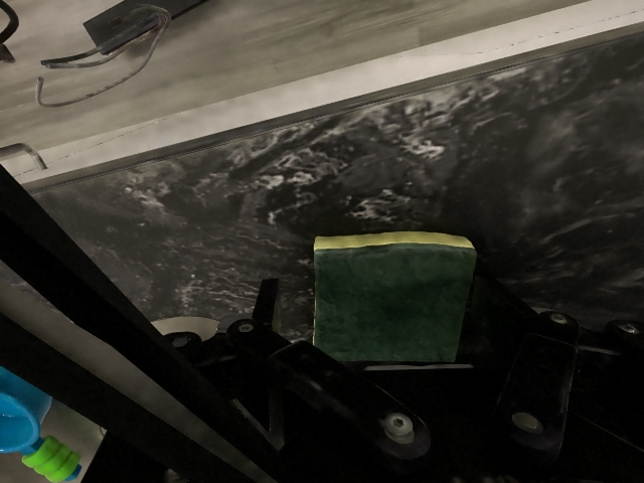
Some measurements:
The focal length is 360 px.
What is the fingertip distance to the spot at pixel (110, 201)? (Unit: centimeters)
It's 13.2 cm.
how much do we translate the arm in the plane normal to the approach direction to target the spot at pixel (337, 134)
(Unit: centimeters)
1.6 cm to the left and 6.9 cm up to line up with the spot at pixel (337, 134).
In which direction and by how much should the end effector translate sideways to align with the spot at pixel (225, 223)? (Unit: centimeters)
It comes to 7.1 cm to the left.
Does pointing the jaws straight at the spot at pixel (225, 223) require an upward or a downward shift in the gripper camera image?
Up from the camera's view.
